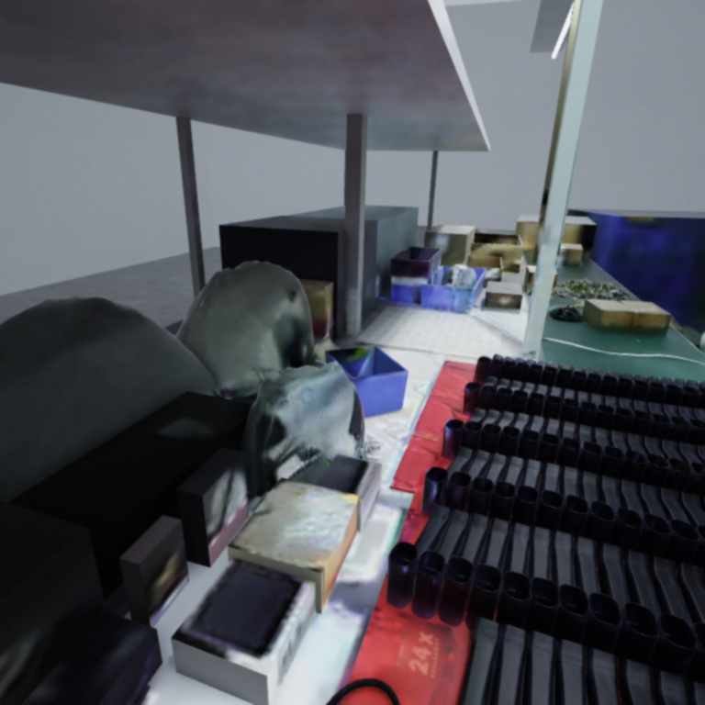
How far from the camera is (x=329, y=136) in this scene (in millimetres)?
1662

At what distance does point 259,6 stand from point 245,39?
112mm

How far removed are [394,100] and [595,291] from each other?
1229 millimetres

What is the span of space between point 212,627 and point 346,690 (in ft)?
0.398

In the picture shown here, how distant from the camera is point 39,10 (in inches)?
16.71

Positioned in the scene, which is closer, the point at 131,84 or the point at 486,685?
the point at 486,685

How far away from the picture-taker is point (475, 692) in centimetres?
35.9

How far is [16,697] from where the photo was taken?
343 millimetres

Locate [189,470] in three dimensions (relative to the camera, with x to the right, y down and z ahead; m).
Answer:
(-0.197, 0.142, 0.556)

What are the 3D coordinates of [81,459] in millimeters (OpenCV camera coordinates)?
(-331, 131, 562)

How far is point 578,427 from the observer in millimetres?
748

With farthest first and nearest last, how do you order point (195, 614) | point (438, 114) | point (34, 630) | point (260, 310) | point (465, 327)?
1. point (465, 327)
2. point (438, 114)
3. point (260, 310)
4. point (195, 614)
5. point (34, 630)

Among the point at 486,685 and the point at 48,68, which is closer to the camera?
the point at 486,685

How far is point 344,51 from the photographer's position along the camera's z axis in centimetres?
53.8

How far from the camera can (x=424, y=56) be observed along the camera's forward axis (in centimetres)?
55.0

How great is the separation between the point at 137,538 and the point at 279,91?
0.729m

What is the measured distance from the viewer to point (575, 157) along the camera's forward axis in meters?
0.979

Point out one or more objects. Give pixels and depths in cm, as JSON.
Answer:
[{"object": "orange sided box", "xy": [311, 528], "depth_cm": 48.2}]
